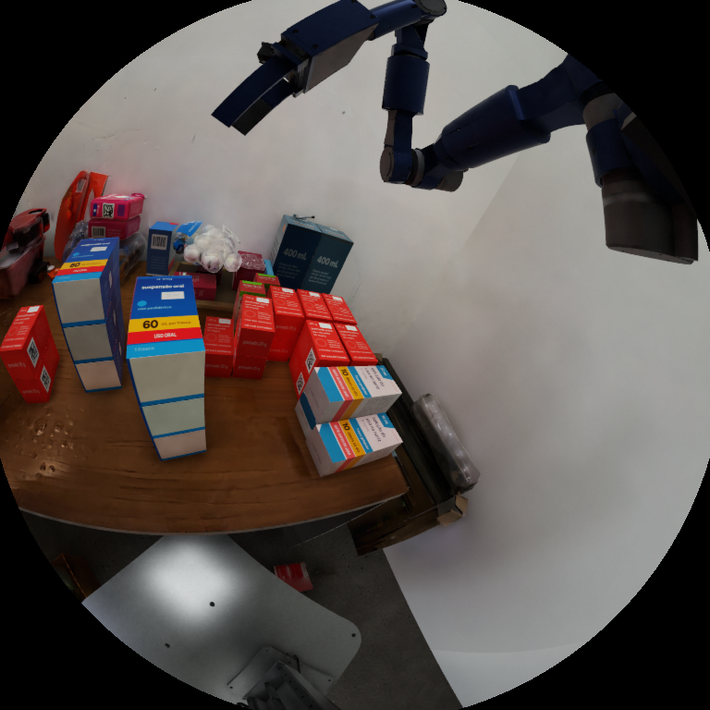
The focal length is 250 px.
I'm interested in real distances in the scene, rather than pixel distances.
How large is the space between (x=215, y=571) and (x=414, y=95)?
37.15 inches

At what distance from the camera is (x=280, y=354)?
38.0 cm

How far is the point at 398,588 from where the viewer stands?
2.467ft

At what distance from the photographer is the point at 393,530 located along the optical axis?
27.35 inches

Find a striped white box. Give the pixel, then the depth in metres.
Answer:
[366,385], 0.306 metres

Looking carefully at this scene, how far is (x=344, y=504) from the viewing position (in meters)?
0.263

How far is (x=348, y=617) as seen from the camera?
59.6cm

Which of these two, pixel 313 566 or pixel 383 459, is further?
pixel 313 566

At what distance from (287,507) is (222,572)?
437 millimetres

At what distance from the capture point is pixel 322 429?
0.923ft

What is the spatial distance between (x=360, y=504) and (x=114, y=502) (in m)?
0.277

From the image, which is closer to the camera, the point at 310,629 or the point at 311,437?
the point at 311,437

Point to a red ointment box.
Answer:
[250, 337]

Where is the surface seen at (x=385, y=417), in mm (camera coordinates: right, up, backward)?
(43, -86, -341)

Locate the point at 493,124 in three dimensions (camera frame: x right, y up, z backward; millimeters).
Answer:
(127, 212, -140)

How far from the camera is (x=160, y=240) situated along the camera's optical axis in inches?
13.72

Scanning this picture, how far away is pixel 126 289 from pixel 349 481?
0.503 m

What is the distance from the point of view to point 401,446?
0.714 meters

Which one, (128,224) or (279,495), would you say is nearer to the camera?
(279,495)
